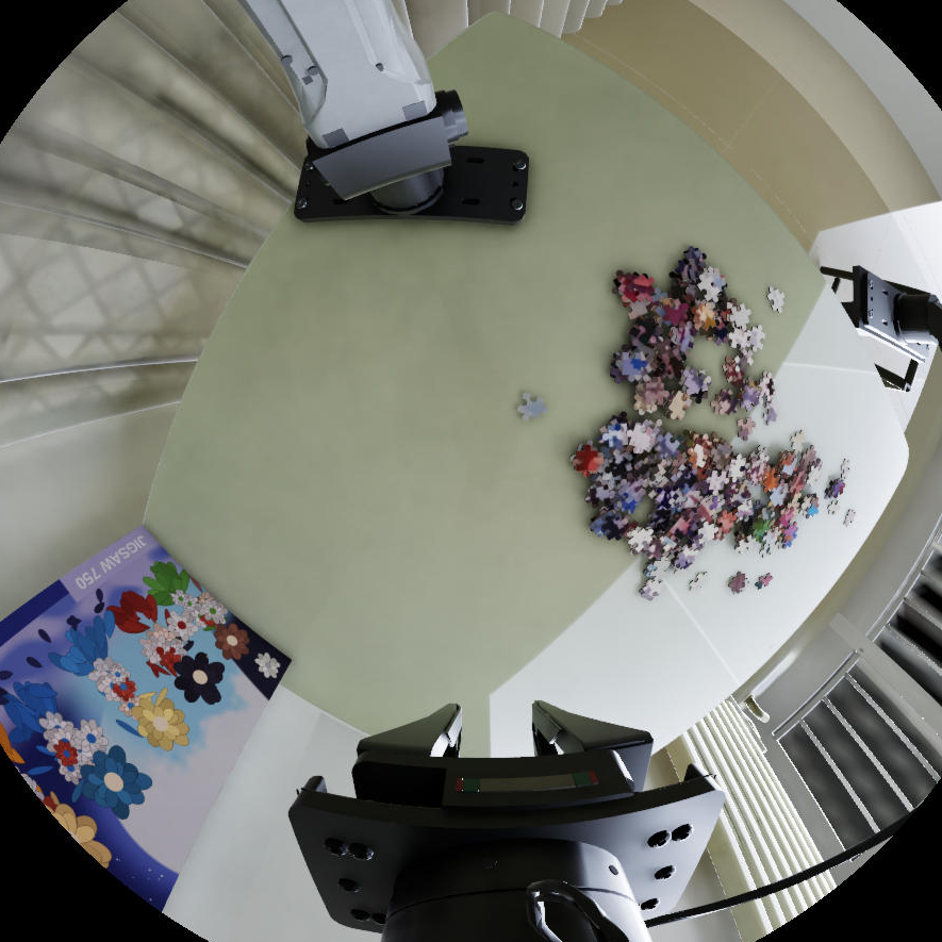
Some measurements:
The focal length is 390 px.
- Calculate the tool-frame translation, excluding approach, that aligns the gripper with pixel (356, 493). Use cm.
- The alignment correction needed for pixel (356, 493) in the gripper frame is 12 centimeters to the left and 10 centimeters up.
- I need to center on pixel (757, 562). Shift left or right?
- For alignment with pixel (757, 562), the direction of travel is right.
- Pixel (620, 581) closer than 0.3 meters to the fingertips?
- Yep.
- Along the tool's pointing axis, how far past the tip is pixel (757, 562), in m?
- Moving straight along its axis, the tool tip reaches the level of pixel (757, 562) after 0.21 meters.
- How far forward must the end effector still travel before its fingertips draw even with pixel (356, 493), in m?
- The approach depth from the fingertips to pixel (356, 493) is about 0.18 meters.
